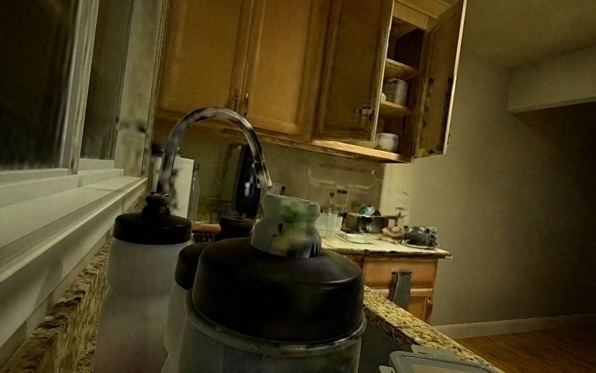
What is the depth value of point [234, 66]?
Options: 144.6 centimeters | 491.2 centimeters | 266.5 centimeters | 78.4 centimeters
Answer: 144.6 centimeters
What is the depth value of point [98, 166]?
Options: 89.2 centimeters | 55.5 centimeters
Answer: 89.2 centimeters
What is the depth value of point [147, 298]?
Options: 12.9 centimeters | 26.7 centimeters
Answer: 26.7 centimeters
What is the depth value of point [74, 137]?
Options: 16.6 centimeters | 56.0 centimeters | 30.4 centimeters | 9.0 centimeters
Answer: 56.0 centimeters
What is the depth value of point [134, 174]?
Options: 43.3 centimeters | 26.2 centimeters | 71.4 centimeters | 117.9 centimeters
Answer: 117.9 centimeters
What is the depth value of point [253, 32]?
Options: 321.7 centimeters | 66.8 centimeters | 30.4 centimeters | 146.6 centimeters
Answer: 146.6 centimeters
